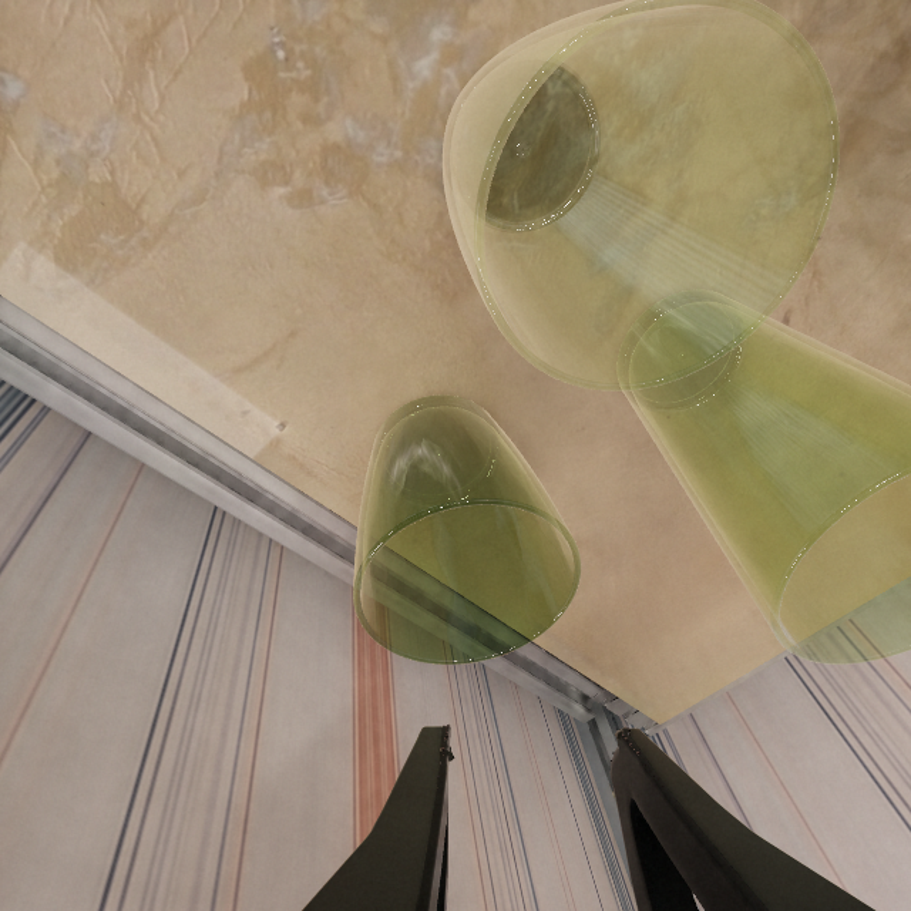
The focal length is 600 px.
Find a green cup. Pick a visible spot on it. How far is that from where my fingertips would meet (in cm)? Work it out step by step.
Where the fingertips would meet: pixel (531, 744), depth ≈ 11.6 cm
Green cup: pixel (461, 483), depth ≈ 19.8 cm
Ahead = object depth − fingertip depth = 19.8 − 11.6 = 8.2 cm
Right of the fingertips ≈ -1.3 cm
Down from the fingertips ≈ -4.7 cm
Straight-line distance = √(ahead² + right² + down²) = √(8.2² + (-1.3)² + (-4.7)²) = 9.5 cm
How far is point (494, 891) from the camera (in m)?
0.31
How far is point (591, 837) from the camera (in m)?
0.42
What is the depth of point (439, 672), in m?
0.41
